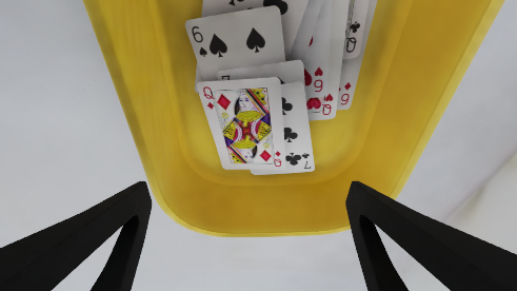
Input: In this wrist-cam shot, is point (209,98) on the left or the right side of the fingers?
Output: left
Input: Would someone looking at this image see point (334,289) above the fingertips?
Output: no
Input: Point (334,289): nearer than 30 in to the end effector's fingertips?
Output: yes
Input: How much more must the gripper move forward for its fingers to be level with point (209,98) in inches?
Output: 3.2 in
